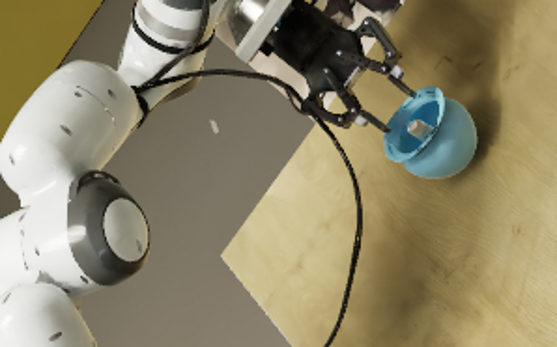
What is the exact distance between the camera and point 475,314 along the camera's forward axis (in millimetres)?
2719

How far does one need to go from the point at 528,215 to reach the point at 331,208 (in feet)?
1.310

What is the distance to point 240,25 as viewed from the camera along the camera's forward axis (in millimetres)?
2906

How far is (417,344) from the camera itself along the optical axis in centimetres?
277.8

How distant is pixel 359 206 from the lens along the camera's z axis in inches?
107.52

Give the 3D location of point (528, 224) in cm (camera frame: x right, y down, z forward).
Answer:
(27.8, 5.7, 272.6)

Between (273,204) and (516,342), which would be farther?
(273,204)

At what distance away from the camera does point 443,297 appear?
2784mm

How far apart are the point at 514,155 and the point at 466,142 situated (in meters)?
0.066

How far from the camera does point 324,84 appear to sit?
2.882 meters

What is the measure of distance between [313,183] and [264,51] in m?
0.343

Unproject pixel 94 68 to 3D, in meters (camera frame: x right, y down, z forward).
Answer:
(-0.202, -0.116, 2.700)

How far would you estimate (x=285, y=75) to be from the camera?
3.749 metres

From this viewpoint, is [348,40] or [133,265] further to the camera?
[348,40]

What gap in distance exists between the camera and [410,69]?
10.136 ft

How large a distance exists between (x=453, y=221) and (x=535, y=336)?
0.270 metres

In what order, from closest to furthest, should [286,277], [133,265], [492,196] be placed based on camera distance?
[133,265] → [492,196] → [286,277]

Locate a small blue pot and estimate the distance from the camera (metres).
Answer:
(445, 120), 2.844 metres
